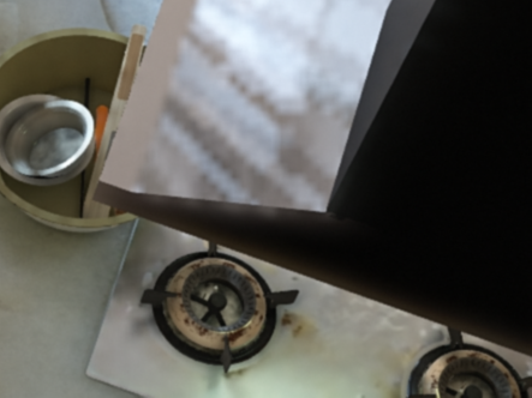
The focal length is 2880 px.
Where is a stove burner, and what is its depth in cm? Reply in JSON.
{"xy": [181, 302], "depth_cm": 431.1}
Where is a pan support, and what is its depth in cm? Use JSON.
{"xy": [270, 301], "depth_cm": 437.5}
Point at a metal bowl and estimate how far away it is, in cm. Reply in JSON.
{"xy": [30, 143], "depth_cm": 443.2}
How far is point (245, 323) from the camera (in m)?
4.313
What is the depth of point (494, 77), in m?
3.203
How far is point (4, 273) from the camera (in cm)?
433.3
